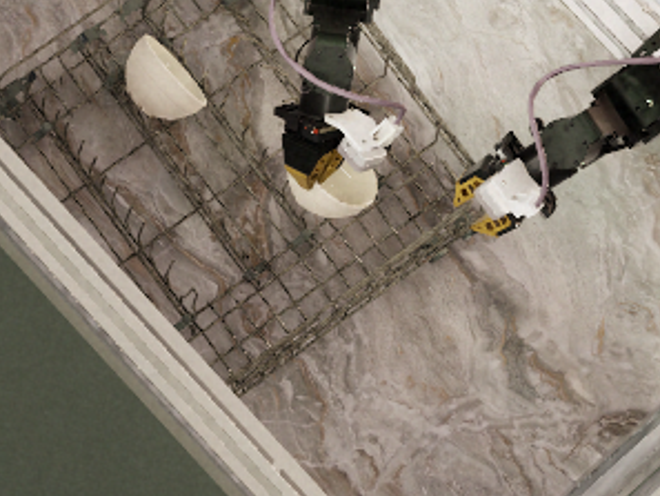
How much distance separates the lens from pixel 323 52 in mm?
3239

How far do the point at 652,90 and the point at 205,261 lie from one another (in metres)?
0.710

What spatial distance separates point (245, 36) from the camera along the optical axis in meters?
3.729

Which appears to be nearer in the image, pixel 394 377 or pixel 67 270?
pixel 67 270

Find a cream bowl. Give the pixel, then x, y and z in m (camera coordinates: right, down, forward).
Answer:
(150,58), at (-0.221, -0.232, 3.573)

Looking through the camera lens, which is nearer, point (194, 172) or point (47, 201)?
point (47, 201)

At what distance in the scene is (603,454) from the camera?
3.661 m

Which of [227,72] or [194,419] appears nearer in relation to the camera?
[194,419]

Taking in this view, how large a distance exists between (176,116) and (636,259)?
2.012ft

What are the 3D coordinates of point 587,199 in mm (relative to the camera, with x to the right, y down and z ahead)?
(329, -62, 3704)

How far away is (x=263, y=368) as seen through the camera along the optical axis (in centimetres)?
350.4

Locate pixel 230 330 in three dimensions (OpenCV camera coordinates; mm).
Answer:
(-125, 103, 3625)

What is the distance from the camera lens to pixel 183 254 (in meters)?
3.691

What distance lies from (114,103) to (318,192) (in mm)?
430

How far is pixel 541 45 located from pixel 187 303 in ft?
1.842

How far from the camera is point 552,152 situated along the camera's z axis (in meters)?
3.213

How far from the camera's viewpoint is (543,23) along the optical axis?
3734mm

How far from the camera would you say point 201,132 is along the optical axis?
12.178ft
